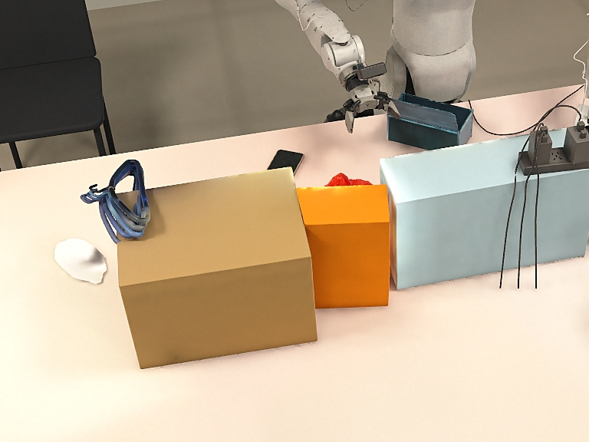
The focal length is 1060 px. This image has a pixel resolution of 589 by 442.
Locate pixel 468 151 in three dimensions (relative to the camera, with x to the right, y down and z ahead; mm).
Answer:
(400, -159, 2435)

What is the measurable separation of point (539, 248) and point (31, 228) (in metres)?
1.28

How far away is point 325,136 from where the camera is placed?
9.663ft

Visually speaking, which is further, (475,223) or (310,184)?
(310,184)

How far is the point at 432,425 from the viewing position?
221.6 cm

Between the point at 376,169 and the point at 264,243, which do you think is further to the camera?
the point at 376,169

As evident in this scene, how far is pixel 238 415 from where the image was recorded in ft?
7.43

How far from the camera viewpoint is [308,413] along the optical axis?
2.26 metres

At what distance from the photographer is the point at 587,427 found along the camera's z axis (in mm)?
2189

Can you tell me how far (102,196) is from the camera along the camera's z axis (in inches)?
92.64

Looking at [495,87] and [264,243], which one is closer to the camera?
[264,243]

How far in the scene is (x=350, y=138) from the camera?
293.1 centimetres

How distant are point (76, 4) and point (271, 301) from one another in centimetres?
180.1

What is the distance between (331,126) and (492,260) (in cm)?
69.7

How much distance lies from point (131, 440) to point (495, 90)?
256.7cm

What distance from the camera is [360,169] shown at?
9.288 ft

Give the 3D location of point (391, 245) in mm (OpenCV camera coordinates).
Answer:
(225, 58, 2468)
